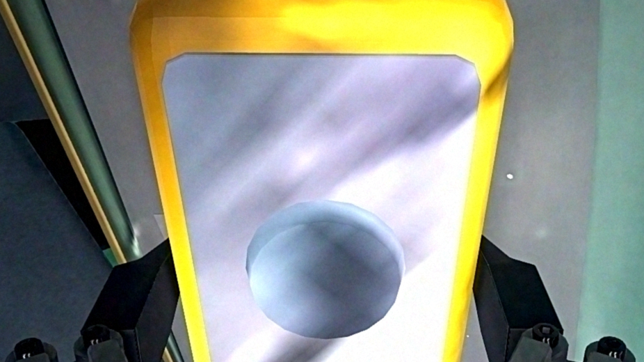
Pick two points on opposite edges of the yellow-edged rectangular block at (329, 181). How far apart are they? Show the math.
Actual size ≈ 7.8 cm
Edges: (157, 180), (490, 183)
Size in the image = sqrt((490 - 157)^2 + (183 - 180)^2) = 333 px
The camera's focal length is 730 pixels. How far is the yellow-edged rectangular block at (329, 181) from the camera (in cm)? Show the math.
Distance from the camera = focal length * actual size / size in the image = 730 * 7.8 / 333 = 17.1 cm
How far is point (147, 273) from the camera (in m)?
0.181
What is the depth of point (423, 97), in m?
0.153
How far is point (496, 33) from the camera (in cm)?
14.8
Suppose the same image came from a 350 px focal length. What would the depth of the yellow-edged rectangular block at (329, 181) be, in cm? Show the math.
Distance from the camera = focal length * actual size / size in the image = 350 * 7.8 / 333 = 8.2 cm
